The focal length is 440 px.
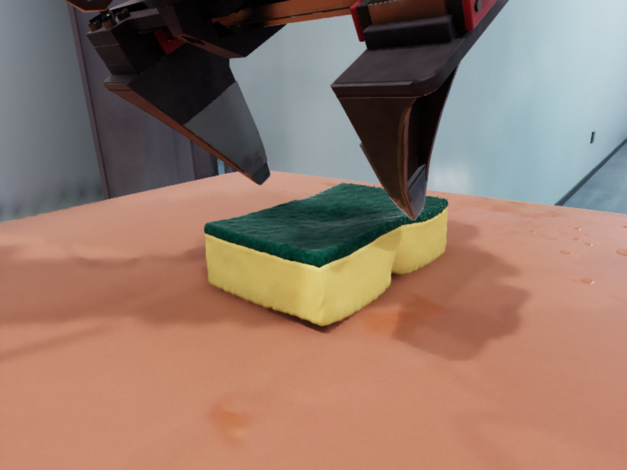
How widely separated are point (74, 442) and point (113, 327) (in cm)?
6.1

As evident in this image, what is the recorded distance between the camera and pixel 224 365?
146 mm

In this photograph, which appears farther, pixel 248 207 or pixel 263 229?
pixel 248 207

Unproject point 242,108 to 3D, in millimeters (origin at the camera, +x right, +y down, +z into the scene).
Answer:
(-34, -61, 213)

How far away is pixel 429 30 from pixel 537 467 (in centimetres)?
10.6

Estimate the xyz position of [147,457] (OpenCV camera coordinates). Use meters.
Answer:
(-0.041, 0.056, 0.111)

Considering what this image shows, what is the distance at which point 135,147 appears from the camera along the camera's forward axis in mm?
636

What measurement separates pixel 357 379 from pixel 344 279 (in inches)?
1.62

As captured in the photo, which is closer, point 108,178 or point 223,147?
point 223,147

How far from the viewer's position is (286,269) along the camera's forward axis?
16.6cm

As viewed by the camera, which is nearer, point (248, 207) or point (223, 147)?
point (223, 147)

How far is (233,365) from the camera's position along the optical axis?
14.6cm

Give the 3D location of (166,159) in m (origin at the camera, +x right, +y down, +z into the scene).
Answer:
(-0.196, -0.101, 0.594)

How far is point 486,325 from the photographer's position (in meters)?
0.165

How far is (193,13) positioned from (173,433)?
12.1 cm

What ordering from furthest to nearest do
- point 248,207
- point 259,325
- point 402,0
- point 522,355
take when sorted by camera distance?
point 248,207, point 259,325, point 522,355, point 402,0

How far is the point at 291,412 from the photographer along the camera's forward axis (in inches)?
4.89

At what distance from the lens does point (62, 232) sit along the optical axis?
0.291 meters

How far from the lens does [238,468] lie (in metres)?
0.107

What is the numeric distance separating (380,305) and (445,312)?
25 millimetres

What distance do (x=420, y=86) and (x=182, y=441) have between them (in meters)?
0.105

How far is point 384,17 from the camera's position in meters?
0.114

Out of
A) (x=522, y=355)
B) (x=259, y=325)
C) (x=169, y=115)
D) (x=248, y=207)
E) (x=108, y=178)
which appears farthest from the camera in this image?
(x=108, y=178)
